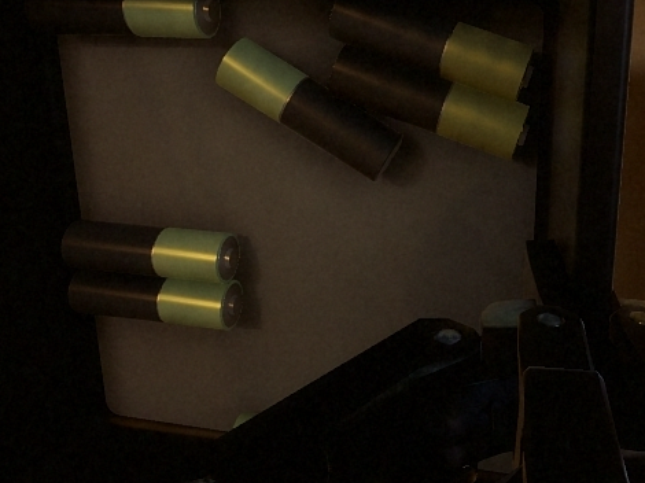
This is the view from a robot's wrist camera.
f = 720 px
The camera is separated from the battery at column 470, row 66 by 0.160 metres.
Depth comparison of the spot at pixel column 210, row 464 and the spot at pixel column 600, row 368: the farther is the spot at pixel column 600, row 368.
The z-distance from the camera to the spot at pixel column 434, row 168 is 0.187 metres.
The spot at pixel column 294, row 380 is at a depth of 0.228 metres.
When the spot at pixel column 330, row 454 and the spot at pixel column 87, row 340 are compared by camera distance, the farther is the spot at pixel column 87, row 340.
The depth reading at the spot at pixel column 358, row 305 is 0.210 metres.
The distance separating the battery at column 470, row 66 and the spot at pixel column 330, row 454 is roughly 0.096 metres.
